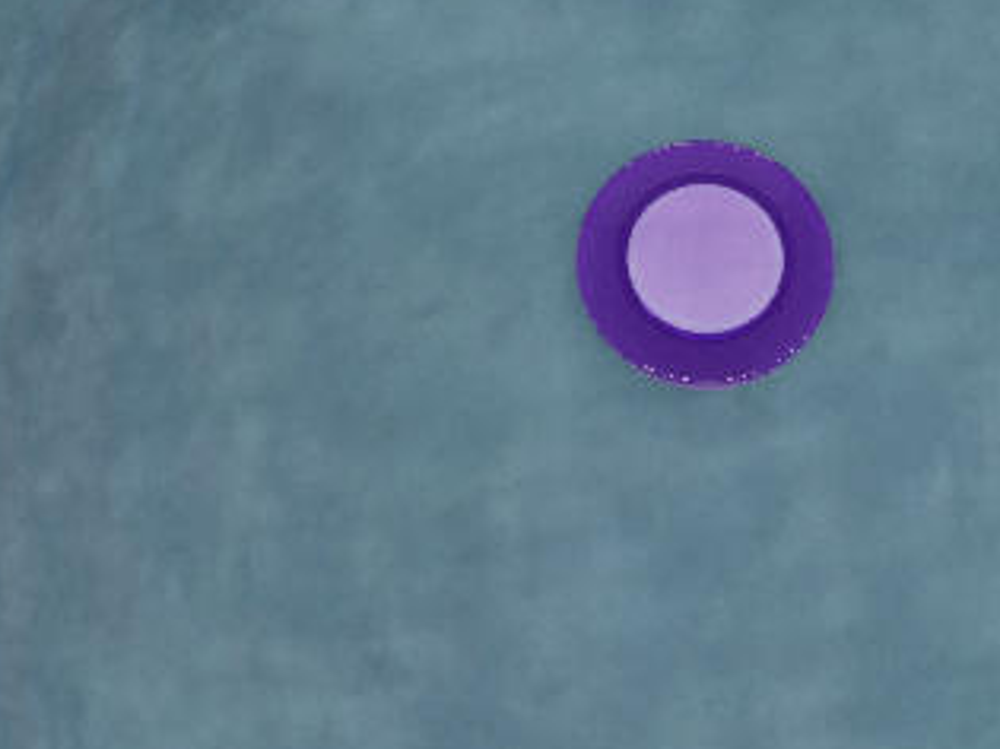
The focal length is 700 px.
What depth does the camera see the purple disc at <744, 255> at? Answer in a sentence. The purple disc at <744, 255> sits about 7.5 centimeters away.
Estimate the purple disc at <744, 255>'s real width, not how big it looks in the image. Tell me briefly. Something like 3.0 centimeters.
